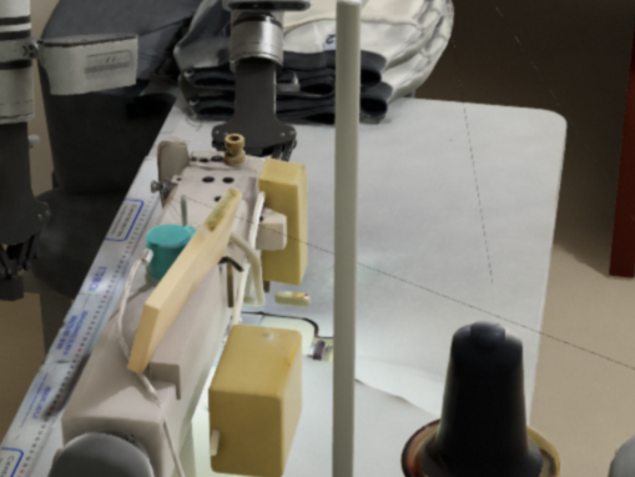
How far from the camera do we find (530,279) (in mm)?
2069

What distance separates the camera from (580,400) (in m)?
3.22

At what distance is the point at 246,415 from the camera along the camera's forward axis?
5.172 ft

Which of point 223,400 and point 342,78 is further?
point 223,400

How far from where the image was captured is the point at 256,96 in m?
2.04

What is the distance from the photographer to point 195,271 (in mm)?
1580

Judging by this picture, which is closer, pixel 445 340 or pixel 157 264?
pixel 157 264

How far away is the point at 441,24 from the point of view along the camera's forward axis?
256.7 centimetres

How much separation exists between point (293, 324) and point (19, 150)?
535 mm

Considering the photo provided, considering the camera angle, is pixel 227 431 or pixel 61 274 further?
pixel 61 274

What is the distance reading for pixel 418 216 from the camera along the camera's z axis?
7.147 ft

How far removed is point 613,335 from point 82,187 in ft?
3.90

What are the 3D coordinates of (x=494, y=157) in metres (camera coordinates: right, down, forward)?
(0.212, -0.096, 2.294)

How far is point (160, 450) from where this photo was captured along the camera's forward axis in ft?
4.96

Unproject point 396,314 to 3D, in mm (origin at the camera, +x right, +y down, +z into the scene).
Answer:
(83, 79, 2012)

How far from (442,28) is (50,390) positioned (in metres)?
0.90

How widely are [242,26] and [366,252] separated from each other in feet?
0.93

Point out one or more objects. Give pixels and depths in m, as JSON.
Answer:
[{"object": "black thread cone", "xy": [475, 461], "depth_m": 1.484}, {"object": "thread stand", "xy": [344, 118], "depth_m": 1.216}]
